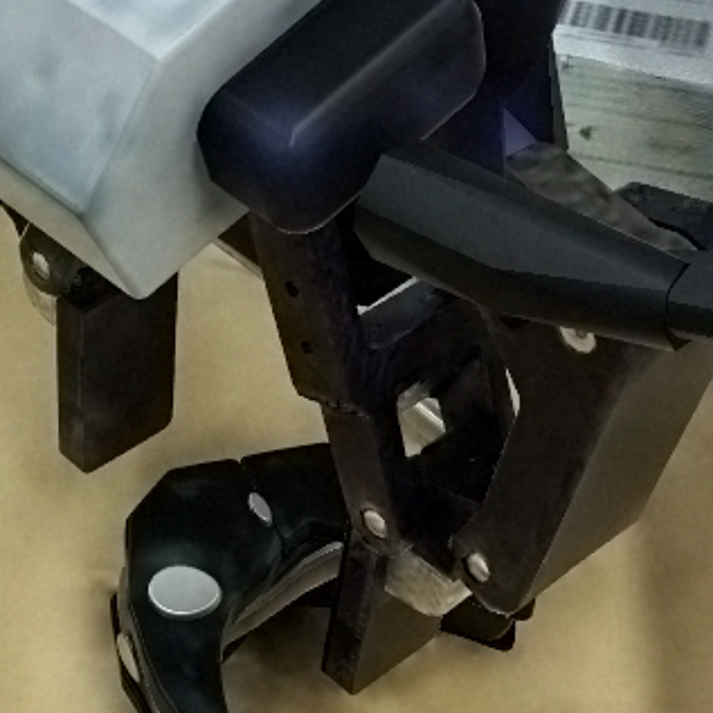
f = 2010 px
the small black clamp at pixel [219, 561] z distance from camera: 0.33 metres
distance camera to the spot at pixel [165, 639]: 0.32 metres
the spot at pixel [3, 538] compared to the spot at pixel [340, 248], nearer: The spot at pixel [340, 248]
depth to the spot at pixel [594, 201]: 0.25 metres
